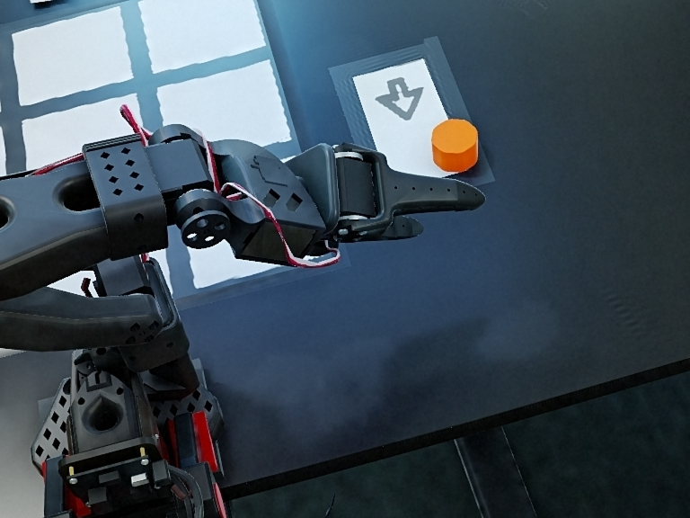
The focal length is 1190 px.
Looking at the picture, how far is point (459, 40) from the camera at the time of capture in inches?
34.39

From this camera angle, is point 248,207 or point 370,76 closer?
point 248,207

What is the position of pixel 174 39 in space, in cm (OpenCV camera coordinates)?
(-12.9, -16.7, 90.7)

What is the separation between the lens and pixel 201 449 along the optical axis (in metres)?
0.669

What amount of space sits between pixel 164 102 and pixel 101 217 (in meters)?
0.330

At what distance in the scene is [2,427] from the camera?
2.372 feet

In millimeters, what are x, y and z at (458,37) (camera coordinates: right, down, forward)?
(83, -163, 876)

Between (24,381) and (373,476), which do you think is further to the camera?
(373,476)

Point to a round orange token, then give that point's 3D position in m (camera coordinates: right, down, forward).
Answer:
[463,145], at (0.078, -0.075, 0.788)

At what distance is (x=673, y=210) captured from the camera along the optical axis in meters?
0.762

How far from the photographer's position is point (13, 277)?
537 mm

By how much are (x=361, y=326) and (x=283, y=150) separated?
157mm

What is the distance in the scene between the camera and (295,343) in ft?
2.412

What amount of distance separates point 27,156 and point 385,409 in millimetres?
334

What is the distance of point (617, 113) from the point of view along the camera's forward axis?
32.11 inches

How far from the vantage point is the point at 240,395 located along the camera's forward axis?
2.355 feet

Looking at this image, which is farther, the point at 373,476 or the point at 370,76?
the point at 373,476

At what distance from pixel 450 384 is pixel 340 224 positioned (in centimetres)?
15.3
